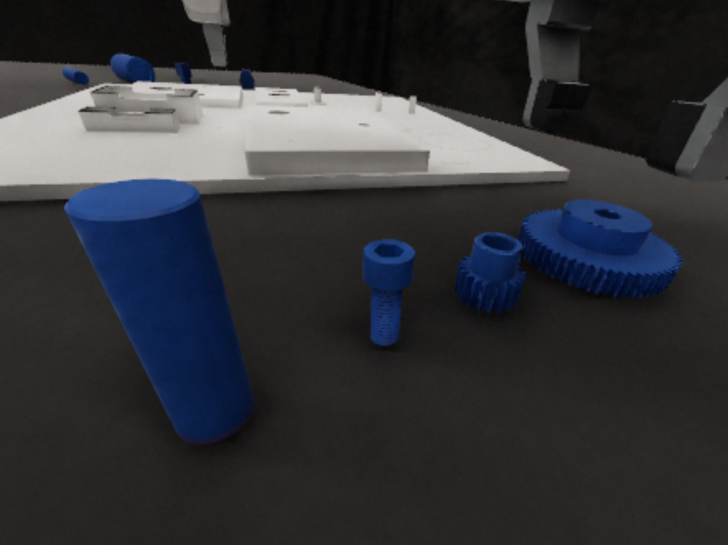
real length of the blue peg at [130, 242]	5.0 cm.
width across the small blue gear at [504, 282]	2.2 cm.
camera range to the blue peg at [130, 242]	4.6 cm.
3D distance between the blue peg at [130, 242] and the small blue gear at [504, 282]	9.7 cm.
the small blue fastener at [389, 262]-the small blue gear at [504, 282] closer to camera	The small blue fastener.
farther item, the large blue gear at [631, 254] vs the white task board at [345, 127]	The white task board.
